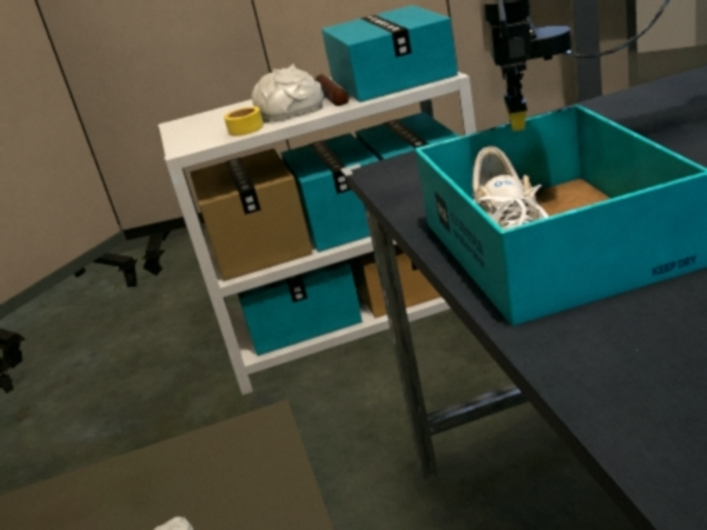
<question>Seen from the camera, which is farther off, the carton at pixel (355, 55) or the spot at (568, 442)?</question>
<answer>The carton at pixel (355, 55).</answer>
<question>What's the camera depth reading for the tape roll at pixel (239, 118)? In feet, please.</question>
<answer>Around 7.1 feet.</answer>
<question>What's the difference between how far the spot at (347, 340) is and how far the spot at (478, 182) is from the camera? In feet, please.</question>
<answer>Around 4.2 feet.</answer>
